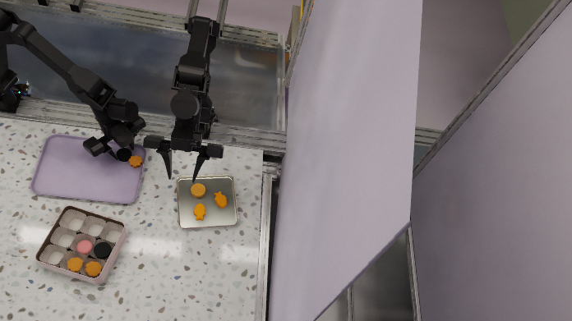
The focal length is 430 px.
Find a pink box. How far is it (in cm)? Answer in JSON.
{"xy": [105, 269], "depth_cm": 116.9}
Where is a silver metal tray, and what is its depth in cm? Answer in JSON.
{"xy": [223, 181], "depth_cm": 139.8}
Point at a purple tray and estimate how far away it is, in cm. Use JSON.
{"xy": [62, 151], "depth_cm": 133.6}
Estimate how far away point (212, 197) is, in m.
1.365
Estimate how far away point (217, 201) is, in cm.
134.8
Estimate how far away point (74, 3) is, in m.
1.582
